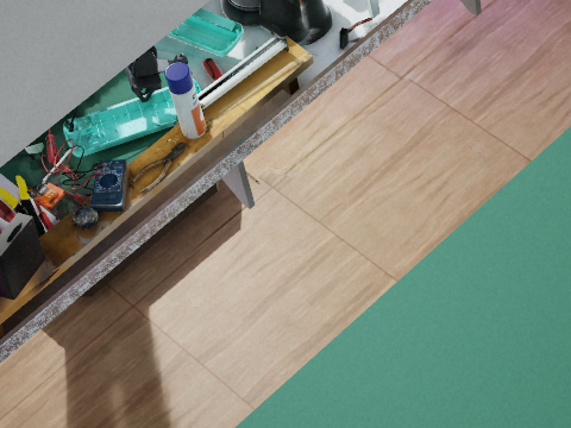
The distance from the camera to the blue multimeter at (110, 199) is 4.26 meters.
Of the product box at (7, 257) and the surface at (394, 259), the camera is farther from the surface at (394, 259).
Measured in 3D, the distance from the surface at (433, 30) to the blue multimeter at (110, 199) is 1.88 meters.
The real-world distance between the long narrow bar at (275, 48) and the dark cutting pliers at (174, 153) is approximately 0.36 meters.
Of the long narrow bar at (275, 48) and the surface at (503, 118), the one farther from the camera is the surface at (503, 118).
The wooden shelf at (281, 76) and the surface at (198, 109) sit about 0.25 meters from each other.
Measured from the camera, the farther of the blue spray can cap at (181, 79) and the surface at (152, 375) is the surface at (152, 375).
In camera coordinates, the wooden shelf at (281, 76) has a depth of 4.43 meters.
